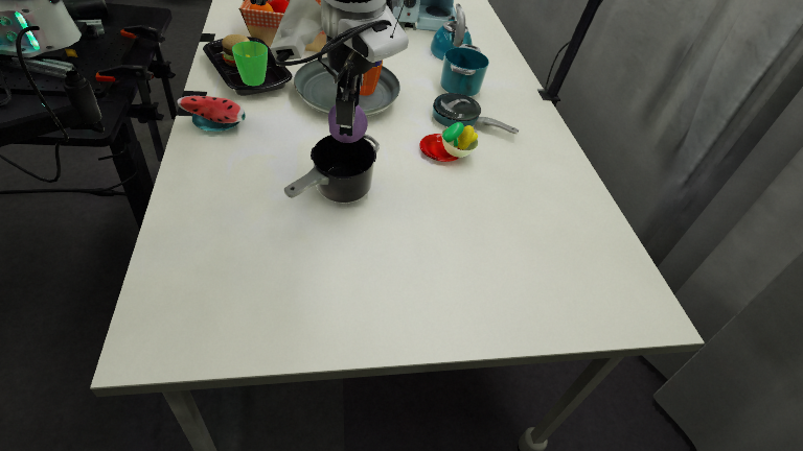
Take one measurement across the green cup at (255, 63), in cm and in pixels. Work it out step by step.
Real span ≈ 6.7 cm
Edges: (236, 63), (266, 63)
Span in the image = 266 - 236 = 30 px
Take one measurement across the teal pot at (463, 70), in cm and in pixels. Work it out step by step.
Real span ≈ 11.2 cm
Edges: (442, 65), (486, 74)
Span in the image = √((486 - 442)² + (74 - 65)²) = 45 px
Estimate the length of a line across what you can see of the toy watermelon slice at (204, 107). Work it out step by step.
Real span ≈ 13.3 cm
Edges: (177, 104), (245, 113)
Span in the image = √((245 - 177)² + (113 - 104)²) = 69 px
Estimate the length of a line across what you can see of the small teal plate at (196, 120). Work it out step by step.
Real span ≈ 8.3 cm
Edges: (192, 120), (231, 127)
Span in the image = √((231 - 192)² + (127 - 120)²) = 40 px
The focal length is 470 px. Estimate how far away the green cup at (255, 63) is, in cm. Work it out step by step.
Distance = focal length · real span / span in the image = 470 · 6.7 / 30 = 105.0 cm
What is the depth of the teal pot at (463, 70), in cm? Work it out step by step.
Distance = focal length · real span / span in the image = 470 · 11.2 / 45 = 117.0 cm
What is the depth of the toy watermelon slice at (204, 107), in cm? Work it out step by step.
Distance = focal length · real span / span in the image = 470 · 13.3 / 69 = 90.6 cm
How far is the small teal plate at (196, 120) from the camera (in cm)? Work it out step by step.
Distance = focal length · real span / span in the image = 470 · 8.3 / 40 = 97.5 cm
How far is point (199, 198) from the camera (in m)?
0.857
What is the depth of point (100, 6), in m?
1.209
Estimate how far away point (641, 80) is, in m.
1.593
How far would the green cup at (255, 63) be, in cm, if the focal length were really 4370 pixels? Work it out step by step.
Distance = focal length · real span / span in the image = 4370 · 6.7 / 30 = 976.0 cm
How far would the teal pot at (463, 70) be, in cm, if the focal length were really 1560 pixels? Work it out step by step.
Distance = focal length · real span / span in the image = 1560 · 11.2 / 45 = 388.3 cm
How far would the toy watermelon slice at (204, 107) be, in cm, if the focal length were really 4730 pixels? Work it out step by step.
Distance = focal length · real span / span in the image = 4730 · 13.3 / 69 = 911.7 cm
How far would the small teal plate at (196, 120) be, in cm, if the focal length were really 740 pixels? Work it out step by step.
Distance = focal length · real span / span in the image = 740 · 8.3 / 40 = 153.6 cm
